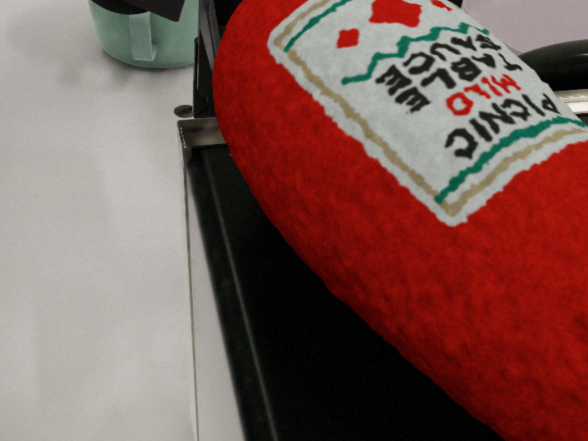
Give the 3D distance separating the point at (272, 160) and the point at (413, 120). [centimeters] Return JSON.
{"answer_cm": 4.0}
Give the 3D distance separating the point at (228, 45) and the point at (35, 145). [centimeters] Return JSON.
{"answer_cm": 44.2}
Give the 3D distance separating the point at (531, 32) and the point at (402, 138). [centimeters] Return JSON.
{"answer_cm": 68.3}
